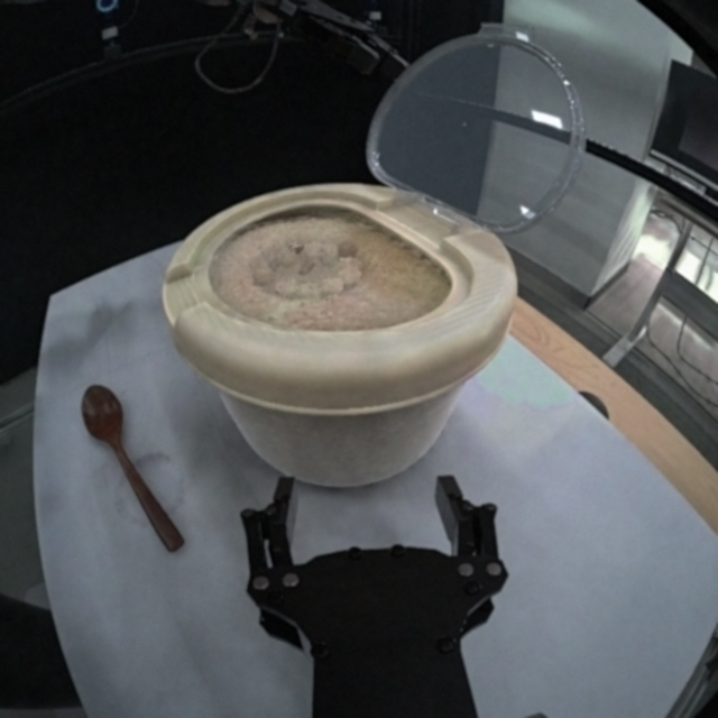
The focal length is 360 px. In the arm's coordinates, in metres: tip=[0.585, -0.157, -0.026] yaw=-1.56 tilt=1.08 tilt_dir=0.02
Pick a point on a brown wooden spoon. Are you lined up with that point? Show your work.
Brown wooden spoon: at (98, 417)
Where the gripper would land if it went straight down: (361, 528)
Offset right in the picture: about -0.243 m
Offset up in the picture: about 0.079 m
Picture right, in the arm's axes = (cos(yaw), sin(yaw)) = (cos(-1.56), sin(-1.56)) = (0.011, -1.000)
Picture up, in the arm's axes = (-sin(yaw), cos(yaw)) = (1.000, 0.011)
Move = offset right * picture right + offset up * picture up = -0.243 * (0.011, -1.000) + 0.079 * (1.000, 0.011) = (0.076, 0.244) m
Goal = tip + move = (0.585, -0.157) + (0.076, 0.244) = (0.661, 0.087) m
Length of the move = sqrt(0.076^2 + 0.244^2) = 0.256 m
Lined up (within 0.02 m)? 0.256 >= 0.02, so no
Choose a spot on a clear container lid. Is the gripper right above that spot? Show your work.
Clear container lid: at (476, 168)
Where the gripper would land if it went straight down: (361, 528)
Offset right in the picture: about 0.062 m
Offset up in the picture: about 0.129 m
Picture right, in the arm's axes = (cos(yaw), sin(yaw)) = (cos(-1.56), sin(-1.56)) = (0.011, -1.000)
Picture up, in the arm's axes = (-sin(yaw), cos(yaw)) = (1.000, 0.011)
Move = offset right * picture right + offset up * picture up = 0.062 * (0.011, -1.000) + 0.129 * (1.000, 0.011) = (0.130, -0.061) m
Goal = tip + move = (0.585, -0.157) + (0.130, -0.061) = (0.715, -0.218) m
Length of the move = sqrt(0.130^2 + (-0.061)^2) = 0.144 m
Lined up (within 0.02 m)? 0.144 >= 0.02, so no
